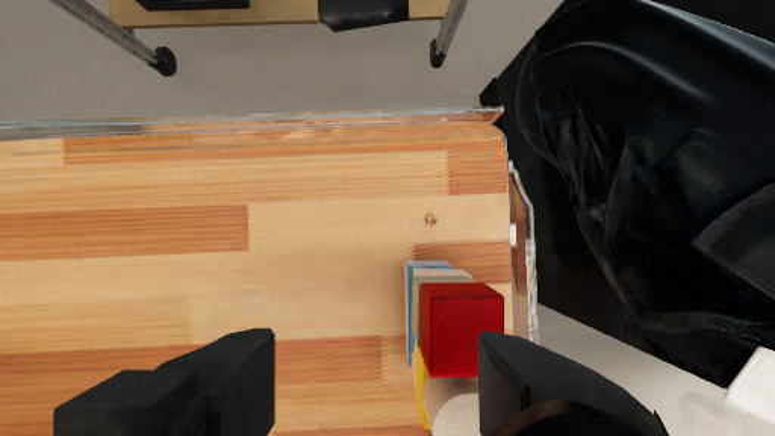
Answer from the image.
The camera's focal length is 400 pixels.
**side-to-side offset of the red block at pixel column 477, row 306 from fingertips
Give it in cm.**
3.7 cm to the right

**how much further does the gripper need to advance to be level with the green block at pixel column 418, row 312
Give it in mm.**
about 74 mm

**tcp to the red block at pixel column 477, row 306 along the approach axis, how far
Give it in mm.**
about 46 mm

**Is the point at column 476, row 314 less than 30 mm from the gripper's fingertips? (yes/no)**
no

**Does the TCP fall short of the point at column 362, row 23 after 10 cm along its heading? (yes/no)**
yes

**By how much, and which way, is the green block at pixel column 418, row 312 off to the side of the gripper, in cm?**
1.7 cm to the right

